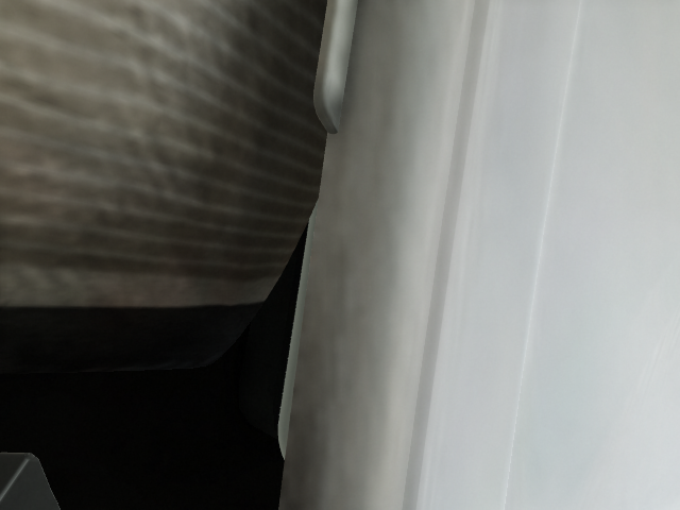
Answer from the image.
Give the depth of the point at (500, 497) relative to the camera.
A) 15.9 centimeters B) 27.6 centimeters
A

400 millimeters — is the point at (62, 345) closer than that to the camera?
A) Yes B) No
A

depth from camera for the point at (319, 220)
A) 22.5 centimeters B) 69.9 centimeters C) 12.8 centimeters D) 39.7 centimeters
C

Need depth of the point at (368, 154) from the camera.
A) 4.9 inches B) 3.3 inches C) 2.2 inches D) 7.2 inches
A

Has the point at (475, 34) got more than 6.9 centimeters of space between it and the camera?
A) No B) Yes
B

